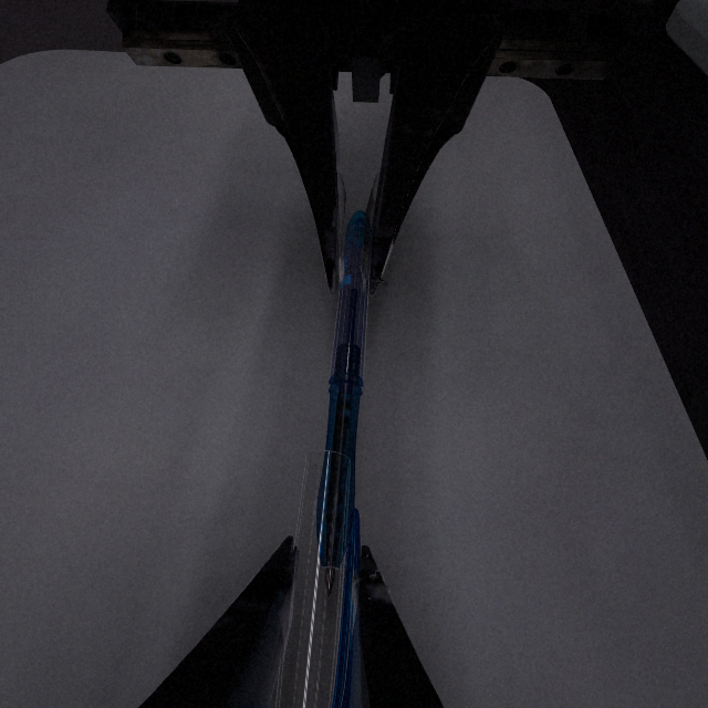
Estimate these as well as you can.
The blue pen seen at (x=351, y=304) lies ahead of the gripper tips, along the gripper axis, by 5.6 cm.
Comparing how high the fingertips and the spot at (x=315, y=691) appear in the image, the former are higher.
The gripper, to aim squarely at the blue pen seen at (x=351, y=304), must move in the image up.
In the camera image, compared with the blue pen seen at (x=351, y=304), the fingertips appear lower.
